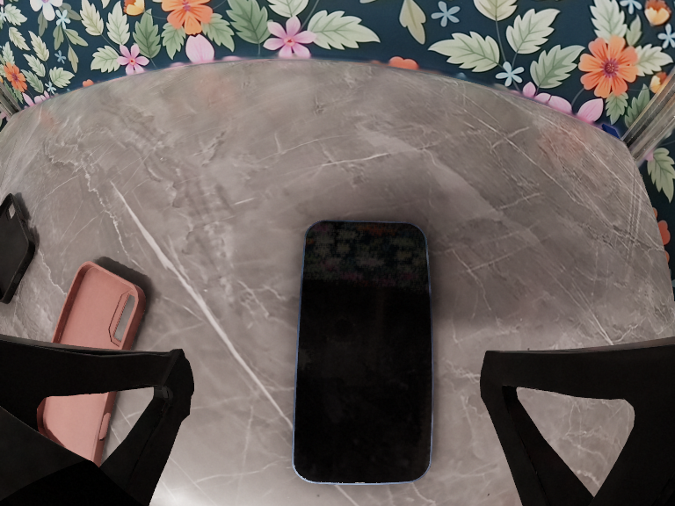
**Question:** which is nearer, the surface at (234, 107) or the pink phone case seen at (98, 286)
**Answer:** the pink phone case seen at (98, 286)

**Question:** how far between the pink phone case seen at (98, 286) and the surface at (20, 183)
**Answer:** 0.274 metres

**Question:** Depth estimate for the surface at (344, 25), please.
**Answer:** 0.254 metres

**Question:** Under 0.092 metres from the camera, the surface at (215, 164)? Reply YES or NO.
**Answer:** NO

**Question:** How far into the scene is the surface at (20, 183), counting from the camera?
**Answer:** 0.223 metres

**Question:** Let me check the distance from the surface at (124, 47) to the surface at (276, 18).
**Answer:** 0.239 metres

